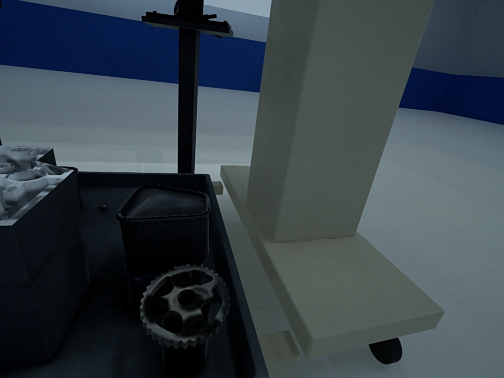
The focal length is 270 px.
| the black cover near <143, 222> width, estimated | 4.2 inches |
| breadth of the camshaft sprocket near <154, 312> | 3.6 inches |
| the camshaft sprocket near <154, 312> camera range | 10.4 inches |
